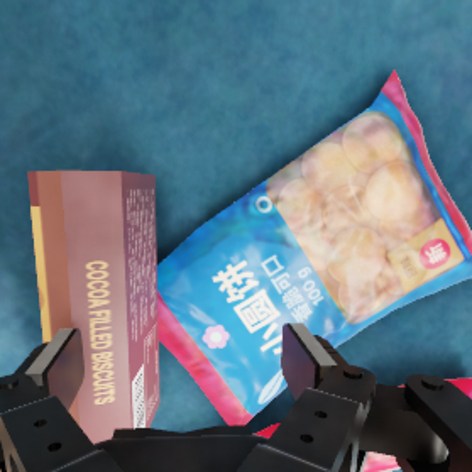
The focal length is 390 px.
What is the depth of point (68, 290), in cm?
14.9
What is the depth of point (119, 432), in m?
0.087
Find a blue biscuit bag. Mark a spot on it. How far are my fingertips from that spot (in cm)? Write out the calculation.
Where the fingertips would meet: at (182, 346), depth ≈ 15.4 cm
Blue biscuit bag: at (290, 263), depth ≈ 20.8 cm
Ahead = object depth − fingertip depth = 20.8 − 15.4 = 5.4 cm
Right of the fingertips ≈ 5.7 cm
Down from the fingertips ≈ -3.5 cm
Distance = √(ahead² + right² + down²) = √(5.4² + 5.7² + (-3.5)²) = 8.6 cm
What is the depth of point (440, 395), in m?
0.096
